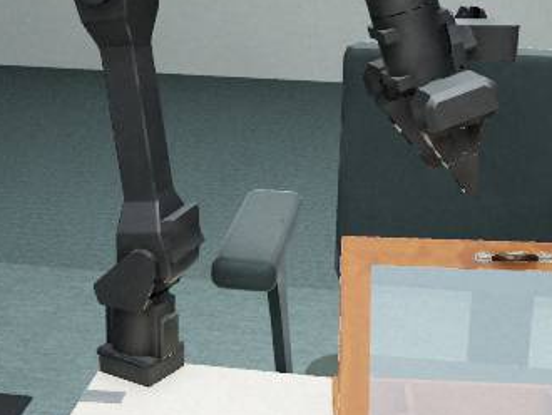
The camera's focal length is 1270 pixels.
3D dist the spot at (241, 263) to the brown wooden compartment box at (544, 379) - 0.4 metres.
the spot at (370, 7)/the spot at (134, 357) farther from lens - The spot at (134, 357).
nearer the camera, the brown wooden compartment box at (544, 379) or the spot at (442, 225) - The brown wooden compartment box at (544, 379).
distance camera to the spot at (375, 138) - 1.6 metres.
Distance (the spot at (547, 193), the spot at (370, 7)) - 0.6 metres.
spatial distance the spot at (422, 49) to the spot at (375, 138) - 0.6 metres.
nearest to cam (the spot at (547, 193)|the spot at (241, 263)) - The spot at (241, 263).
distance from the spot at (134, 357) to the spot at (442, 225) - 0.5 metres.
